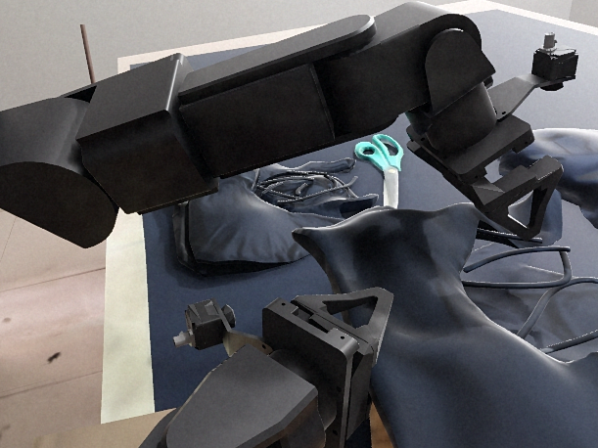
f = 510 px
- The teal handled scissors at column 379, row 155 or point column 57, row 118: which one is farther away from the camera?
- the teal handled scissors at column 379, row 155
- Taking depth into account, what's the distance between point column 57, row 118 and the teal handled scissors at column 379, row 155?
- 0.521 m
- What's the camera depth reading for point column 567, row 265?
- 0.461 m
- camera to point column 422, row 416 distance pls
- 0.308 m
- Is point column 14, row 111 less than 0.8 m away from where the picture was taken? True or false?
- true
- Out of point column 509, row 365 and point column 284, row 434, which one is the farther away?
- point column 509, row 365
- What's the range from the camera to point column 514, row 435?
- 0.299 m
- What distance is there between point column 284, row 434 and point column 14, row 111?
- 0.351 m
